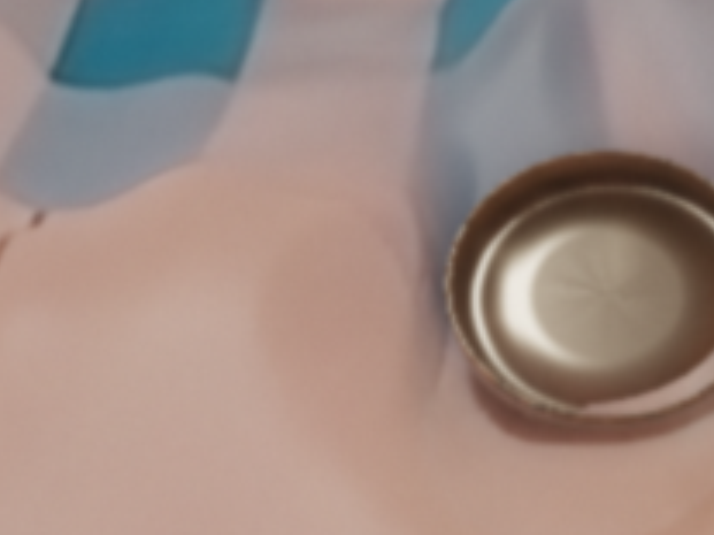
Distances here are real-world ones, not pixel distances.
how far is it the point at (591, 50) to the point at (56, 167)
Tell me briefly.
Approximately 6.1 inches.
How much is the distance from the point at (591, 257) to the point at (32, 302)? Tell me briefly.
Approximately 5.6 inches.
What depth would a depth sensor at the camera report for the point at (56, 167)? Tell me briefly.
That's 22.2 inches.
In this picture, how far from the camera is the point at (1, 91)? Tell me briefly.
Somewhere near 23.0 inches.
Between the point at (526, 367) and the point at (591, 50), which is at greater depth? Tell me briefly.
The point at (591, 50) is further away.
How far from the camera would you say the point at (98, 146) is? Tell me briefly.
22.5 inches.
